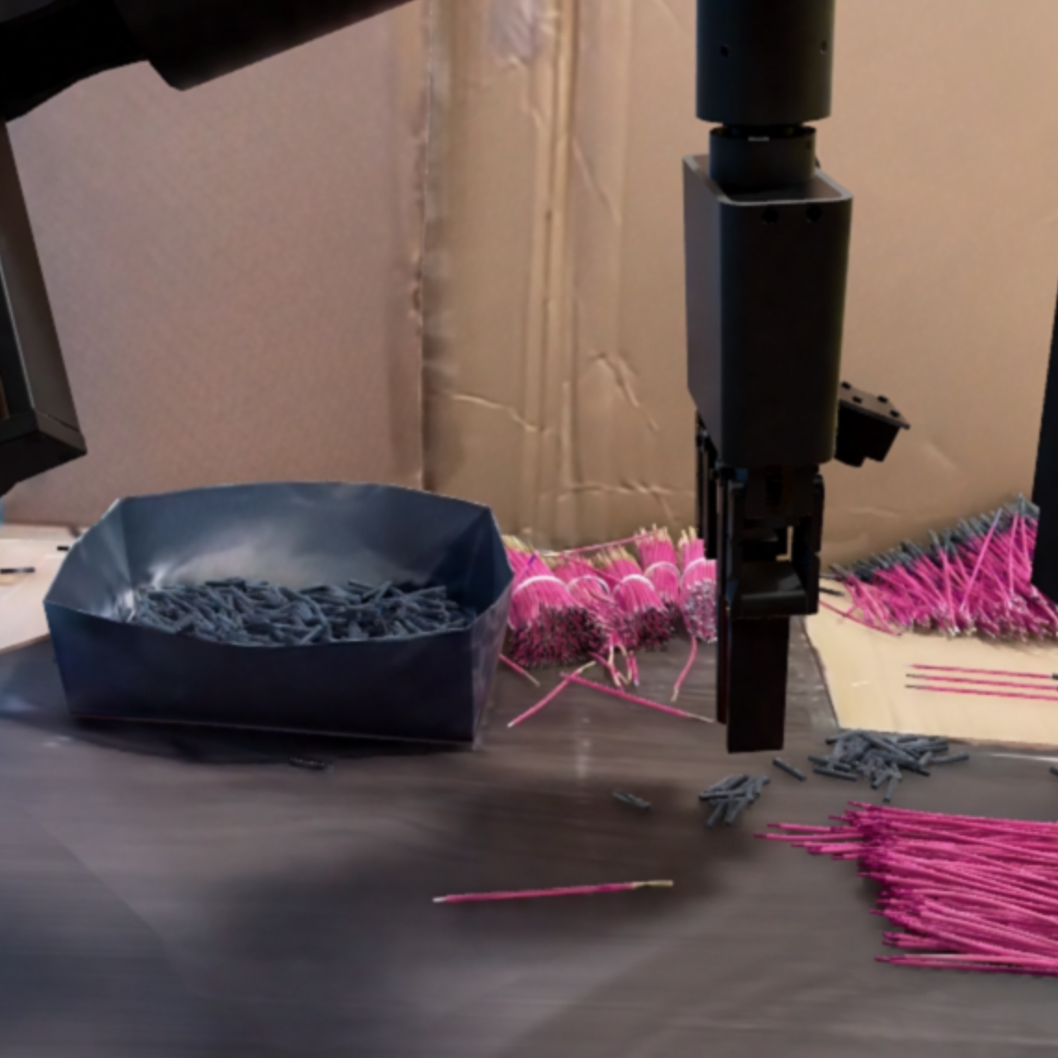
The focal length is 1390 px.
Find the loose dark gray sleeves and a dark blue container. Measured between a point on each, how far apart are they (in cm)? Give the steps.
Loose dark gray sleeves: pixel (875, 760), depth ≈ 64.9 cm
Dark blue container: pixel (382, 697), depth ≈ 64.1 cm
Gap across the image ≈ 23.1 cm
Depth gap = 64.9 − 64.1 = 0.8 cm
Straight-line distance = √(gap across the image² + depth gap²) = √(23.1² + 0.8²) = 23.1 cm
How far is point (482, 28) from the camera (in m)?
0.858
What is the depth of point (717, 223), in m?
0.460
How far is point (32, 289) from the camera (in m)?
0.405
